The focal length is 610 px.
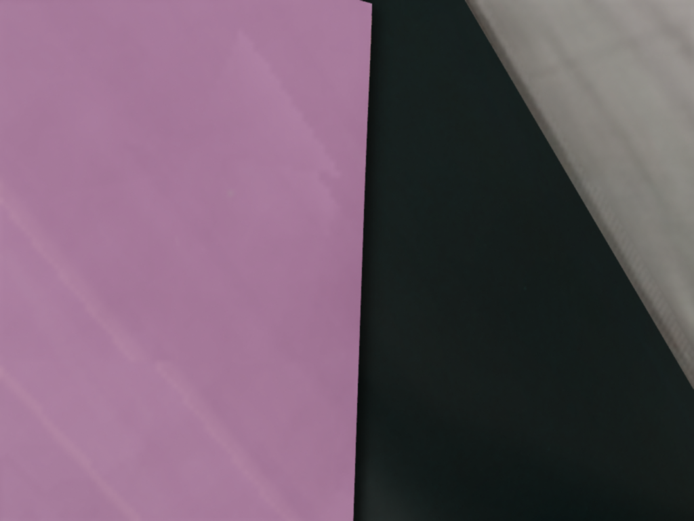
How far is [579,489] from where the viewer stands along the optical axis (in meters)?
0.247

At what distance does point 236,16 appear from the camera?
0.193 m

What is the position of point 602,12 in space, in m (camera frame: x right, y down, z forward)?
(0.099, -0.096, 0.235)

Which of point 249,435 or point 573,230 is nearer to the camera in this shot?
point 249,435

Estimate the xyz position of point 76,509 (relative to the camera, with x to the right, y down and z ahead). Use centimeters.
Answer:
(-7.3, 6.8, 16.5)

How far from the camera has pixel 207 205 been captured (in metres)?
0.186

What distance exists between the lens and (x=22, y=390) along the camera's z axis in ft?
0.530

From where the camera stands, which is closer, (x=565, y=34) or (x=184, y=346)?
(x=184, y=346)

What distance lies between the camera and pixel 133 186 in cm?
17.7

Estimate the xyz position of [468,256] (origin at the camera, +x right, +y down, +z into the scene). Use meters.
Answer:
(0.047, -0.002, 0.232)

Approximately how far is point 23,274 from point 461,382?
151 millimetres

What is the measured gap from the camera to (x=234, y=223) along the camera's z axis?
0.189 meters

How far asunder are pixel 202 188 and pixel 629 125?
18.2cm

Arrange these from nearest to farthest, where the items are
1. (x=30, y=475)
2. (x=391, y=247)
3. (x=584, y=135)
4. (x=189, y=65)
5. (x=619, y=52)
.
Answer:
(x=30, y=475) → (x=189, y=65) → (x=391, y=247) → (x=619, y=52) → (x=584, y=135)

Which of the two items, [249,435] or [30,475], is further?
[249,435]

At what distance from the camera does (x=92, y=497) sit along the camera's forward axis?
167 mm

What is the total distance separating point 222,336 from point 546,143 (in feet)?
0.511

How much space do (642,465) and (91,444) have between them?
0.223 metres

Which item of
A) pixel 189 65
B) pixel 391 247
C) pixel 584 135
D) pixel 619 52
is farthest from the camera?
pixel 584 135

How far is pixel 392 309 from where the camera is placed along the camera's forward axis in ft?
0.713

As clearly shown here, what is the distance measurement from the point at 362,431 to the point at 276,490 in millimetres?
37

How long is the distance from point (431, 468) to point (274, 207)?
109 mm

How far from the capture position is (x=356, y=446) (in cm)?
20.8
